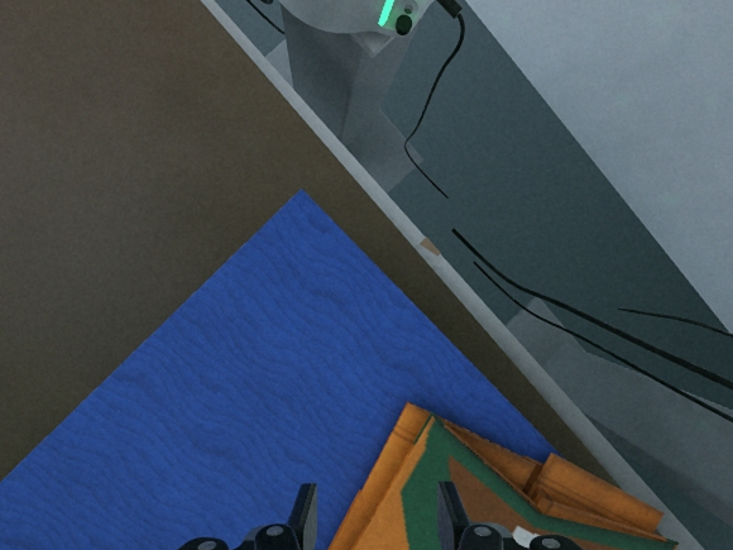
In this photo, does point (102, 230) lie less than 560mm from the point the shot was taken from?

yes

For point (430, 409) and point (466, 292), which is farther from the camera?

point (466, 292)

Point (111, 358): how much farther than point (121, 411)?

81mm

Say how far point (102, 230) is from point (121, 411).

141mm

